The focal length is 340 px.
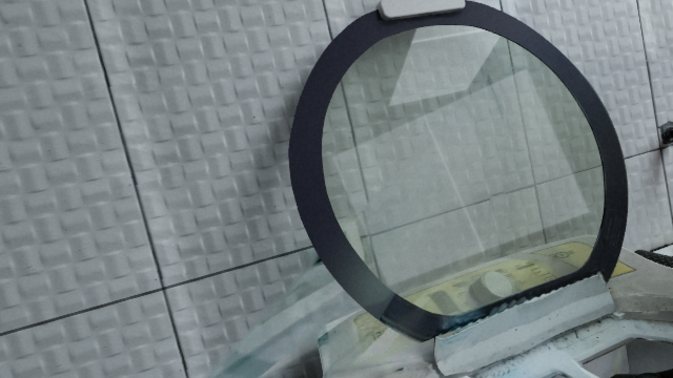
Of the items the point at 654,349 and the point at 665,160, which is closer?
the point at 654,349

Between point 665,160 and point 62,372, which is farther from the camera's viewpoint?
point 665,160

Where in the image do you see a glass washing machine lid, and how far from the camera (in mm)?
(449, 124), 542 mm

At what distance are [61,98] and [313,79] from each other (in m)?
0.36

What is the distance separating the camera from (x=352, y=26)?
540 mm

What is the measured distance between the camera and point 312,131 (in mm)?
494

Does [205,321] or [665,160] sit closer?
[205,321]

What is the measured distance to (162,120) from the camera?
1.712ft

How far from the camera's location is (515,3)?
674mm

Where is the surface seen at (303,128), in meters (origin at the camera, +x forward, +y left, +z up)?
(0.492, 0.048, 0.087)

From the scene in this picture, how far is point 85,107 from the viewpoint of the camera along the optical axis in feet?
1.63

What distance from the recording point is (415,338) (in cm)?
46.4

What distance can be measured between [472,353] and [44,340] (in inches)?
23.88

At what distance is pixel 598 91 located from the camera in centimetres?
72.8

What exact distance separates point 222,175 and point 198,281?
0.17 meters

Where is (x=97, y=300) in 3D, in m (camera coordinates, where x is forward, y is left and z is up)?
(0.504, 0.354, -0.166)

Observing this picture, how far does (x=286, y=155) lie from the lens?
56.9 cm

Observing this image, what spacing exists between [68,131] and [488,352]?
26.49 inches
